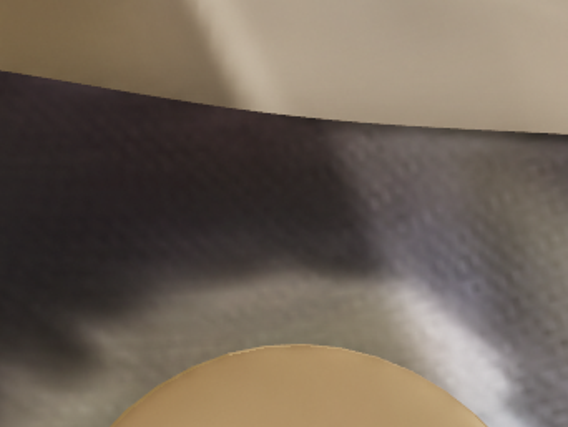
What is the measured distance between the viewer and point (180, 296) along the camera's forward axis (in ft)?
0.401

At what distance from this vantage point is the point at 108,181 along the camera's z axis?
121mm

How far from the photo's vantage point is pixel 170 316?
12.2cm

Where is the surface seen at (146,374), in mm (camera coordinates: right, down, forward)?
(-14, 16, 120)

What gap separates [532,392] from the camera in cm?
12.2

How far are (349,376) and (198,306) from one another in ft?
0.060

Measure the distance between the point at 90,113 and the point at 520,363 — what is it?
0.051m

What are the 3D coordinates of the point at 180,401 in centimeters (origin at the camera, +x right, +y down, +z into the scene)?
(-1.0, 1.7, 11.1)

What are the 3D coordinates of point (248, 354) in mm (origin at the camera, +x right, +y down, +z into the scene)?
(-3, 13, 114)

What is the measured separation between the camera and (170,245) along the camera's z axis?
12.2 centimetres

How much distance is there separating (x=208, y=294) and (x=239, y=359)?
0.011 meters

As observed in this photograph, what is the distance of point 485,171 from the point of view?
12.7 cm

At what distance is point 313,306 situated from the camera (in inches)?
4.91

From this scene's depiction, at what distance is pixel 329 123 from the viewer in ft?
0.416

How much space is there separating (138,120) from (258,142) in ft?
0.042

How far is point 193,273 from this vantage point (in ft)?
0.403
